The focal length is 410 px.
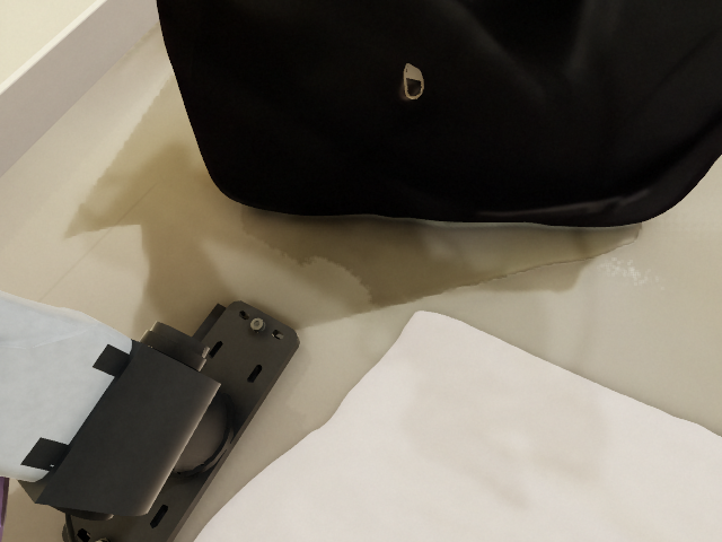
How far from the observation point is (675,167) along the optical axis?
31.5cm

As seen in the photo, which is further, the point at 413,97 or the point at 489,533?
the point at 489,533

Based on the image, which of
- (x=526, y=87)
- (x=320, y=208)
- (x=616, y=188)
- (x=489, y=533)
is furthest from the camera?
(x=320, y=208)

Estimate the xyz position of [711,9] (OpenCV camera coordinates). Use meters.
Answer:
(0.196, -0.146, 0.227)

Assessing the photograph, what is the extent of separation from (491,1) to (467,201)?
0.466 ft

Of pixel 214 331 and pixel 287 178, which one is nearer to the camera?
pixel 214 331

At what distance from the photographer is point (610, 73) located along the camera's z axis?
0.242m

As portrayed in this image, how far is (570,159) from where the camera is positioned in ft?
0.957

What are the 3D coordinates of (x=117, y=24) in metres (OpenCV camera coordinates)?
(-0.327, -0.332, 0.548)

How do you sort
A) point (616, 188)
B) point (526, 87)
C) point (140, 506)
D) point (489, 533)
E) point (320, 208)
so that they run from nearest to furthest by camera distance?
1. point (140, 506)
2. point (526, 87)
3. point (489, 533)
4. point (616, 188)
5. point (320, 208)

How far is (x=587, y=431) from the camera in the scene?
0.302 m

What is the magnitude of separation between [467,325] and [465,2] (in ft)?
0.782

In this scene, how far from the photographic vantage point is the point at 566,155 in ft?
0.940

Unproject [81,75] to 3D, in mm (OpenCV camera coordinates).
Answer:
(-361, -253, 526)

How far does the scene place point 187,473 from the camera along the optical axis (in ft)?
0.919

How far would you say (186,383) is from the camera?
195mm

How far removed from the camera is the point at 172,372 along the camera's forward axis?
188mm

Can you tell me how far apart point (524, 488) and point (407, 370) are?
11.5 centimetres

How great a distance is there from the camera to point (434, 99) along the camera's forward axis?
270 mm

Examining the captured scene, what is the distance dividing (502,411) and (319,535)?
0.529ft

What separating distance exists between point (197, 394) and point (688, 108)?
356 millimetres

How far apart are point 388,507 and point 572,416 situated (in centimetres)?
15.4

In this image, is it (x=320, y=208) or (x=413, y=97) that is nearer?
(x=413, y=97)
